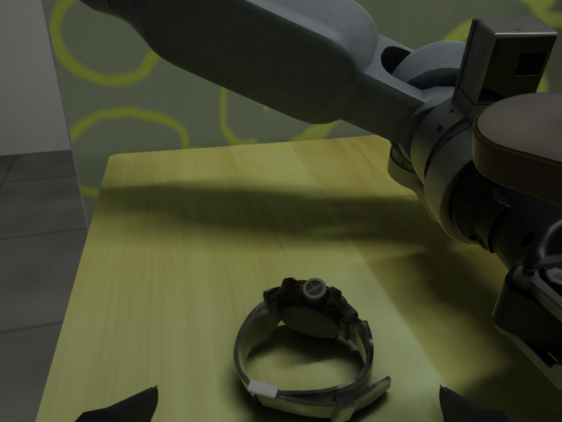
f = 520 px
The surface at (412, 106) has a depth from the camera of 14 inches.
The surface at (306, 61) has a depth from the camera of 13 inches.
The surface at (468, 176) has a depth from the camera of 11 inches.
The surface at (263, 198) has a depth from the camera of 19 inches.
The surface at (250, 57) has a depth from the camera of 14 inches.
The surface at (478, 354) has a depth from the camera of 11 inches.
